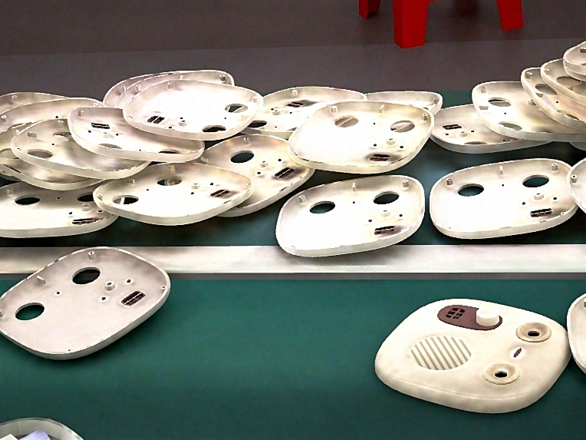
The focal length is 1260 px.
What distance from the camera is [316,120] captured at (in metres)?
1.020

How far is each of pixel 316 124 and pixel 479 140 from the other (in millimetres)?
131

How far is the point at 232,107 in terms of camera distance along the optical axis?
3.743 feet

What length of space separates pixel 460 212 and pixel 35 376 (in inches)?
12.80

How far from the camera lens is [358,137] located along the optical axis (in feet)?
3.249

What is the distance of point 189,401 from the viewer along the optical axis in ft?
2.413

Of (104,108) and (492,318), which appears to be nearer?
(492,318)

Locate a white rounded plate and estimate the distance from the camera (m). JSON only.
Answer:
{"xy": [179, 100], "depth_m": 1.071}

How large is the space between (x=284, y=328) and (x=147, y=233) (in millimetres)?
172

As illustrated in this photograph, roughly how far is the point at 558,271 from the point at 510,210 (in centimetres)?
8.3

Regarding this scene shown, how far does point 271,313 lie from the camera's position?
818 mm

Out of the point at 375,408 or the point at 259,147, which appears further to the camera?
the point at 259,147

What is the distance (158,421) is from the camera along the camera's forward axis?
0.721 meters

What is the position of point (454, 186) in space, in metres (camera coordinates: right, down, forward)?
(0.121, -0.025, 0.945)

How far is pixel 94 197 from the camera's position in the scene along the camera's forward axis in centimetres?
92.3

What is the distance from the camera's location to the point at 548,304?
80.0 cm

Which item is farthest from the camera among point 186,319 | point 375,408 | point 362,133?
point 362,133

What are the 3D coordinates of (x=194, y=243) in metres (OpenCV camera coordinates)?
(-0.071, 0.017, 0.905)
